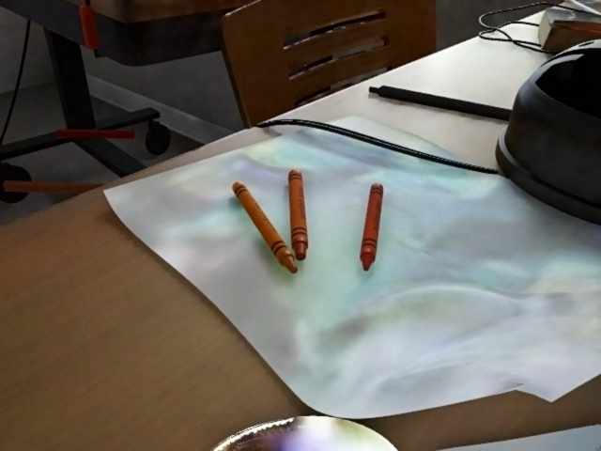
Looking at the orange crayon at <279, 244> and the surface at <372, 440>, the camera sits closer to the surface at <372, 440>.
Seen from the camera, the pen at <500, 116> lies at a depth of 42.9 cm.
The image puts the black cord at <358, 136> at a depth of 36.6 cm.
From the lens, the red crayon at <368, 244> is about 26.0 cm away.
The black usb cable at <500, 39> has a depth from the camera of 63.5 cm.
